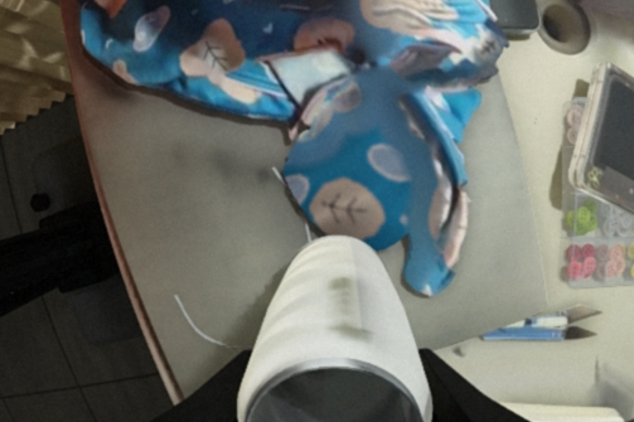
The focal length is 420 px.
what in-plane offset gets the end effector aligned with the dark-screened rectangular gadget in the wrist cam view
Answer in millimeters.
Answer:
right by 182 millimetres and up by 54 millimetres
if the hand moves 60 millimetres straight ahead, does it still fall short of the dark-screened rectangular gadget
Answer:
yes
